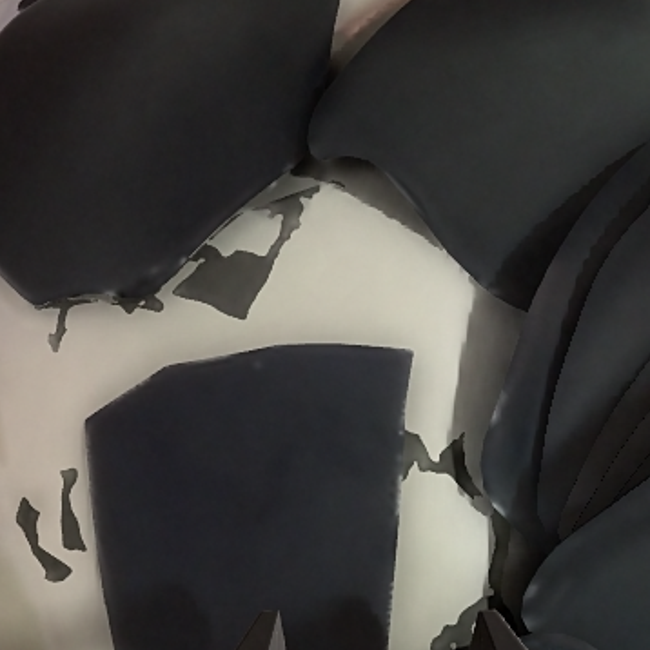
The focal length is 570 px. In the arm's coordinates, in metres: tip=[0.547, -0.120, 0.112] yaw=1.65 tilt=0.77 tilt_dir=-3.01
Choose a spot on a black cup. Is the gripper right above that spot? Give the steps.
Black cup: at (198, 98)
Going straight down, the gripper lands at: (382, 608)
Error right in the picture ≈ -0.046 m
Error up in the picture ≈ 0.124 m
Picture right, in the arm's axes = (cos(yaw), sin(yaw)) = (cos(1.65), sin(1.65)) = (-0.079, 0.997)
Picture up, in the arm's axes = (-sin(yaw), cos(yaw)) = (-0.997, -0.079)
Move = error right × picture right + error up × picture up = -0.046 × (-0.079, 0.997) + 0.124 × (-0.997, -0.079) = (-0.120, -0.056) m
Goal = tip + move = (0.547, -0.120) + (-0.120, -0.056) = (0.427, -0.176) m
Distance to move = √((-0.120)² + (-0.056)²) = 0.132 m
Lined up (within 0.02 m)? 0.132 ≥ 0.02, so no
